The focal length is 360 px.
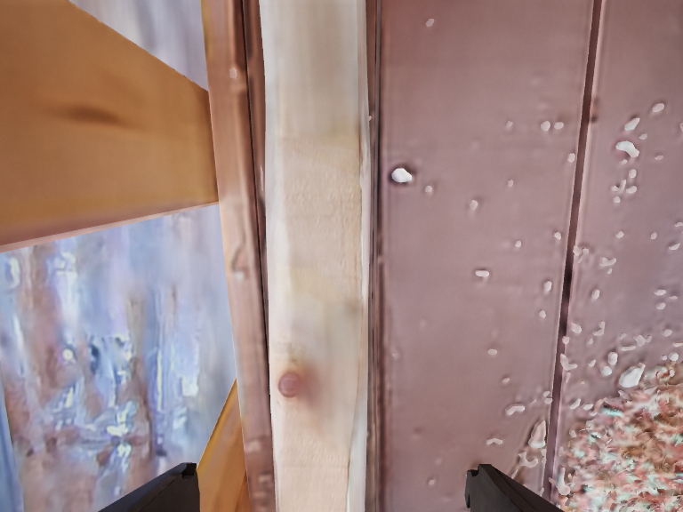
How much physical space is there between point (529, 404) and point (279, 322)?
0.137m

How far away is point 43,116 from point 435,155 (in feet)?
0.442

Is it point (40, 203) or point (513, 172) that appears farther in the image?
point (513, 172)

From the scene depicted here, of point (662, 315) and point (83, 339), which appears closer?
point (662, 315)

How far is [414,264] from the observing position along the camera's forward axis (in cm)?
16.9

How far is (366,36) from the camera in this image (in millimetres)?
151

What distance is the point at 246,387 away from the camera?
0.632ft

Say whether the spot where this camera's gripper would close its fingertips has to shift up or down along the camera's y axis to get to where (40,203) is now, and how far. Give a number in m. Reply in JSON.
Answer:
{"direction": "up", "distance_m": 0.068}

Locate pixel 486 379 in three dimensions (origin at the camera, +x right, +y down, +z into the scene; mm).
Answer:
(74, 63, 183)

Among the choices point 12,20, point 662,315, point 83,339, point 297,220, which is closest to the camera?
point 12,20

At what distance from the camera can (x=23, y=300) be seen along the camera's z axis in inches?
24.63

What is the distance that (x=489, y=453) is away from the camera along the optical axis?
0.632 ft

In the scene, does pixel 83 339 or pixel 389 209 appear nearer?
pixel 389 209

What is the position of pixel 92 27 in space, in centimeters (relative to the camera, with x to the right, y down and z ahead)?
(-6.1, -5.6, 8.7)

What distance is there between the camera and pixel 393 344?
177 mm

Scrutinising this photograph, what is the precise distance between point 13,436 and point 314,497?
752 millimetres

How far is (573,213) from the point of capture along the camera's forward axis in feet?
0.566

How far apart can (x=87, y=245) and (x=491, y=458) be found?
2.292 feet

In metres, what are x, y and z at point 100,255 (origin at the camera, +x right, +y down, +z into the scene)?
(-0.427, -0.001, 0.631)

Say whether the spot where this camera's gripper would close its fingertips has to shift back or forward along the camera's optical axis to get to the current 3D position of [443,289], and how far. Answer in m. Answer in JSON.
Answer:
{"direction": "forward", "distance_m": 0.082}

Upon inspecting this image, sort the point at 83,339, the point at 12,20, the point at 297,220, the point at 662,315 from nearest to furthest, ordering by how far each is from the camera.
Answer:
the point at 12,20 < the point at 297,220 < the point at 662,315 < the point at 83,339

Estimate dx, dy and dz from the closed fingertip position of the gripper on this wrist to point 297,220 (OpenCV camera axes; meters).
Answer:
(-0.016, -0.072, 0.057)

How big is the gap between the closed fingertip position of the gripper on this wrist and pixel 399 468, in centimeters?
12.2

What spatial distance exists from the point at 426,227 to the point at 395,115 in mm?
51

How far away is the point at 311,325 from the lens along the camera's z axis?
158 mm

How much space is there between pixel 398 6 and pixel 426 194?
0.253 feet

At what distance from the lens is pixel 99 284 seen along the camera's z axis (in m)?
0.635
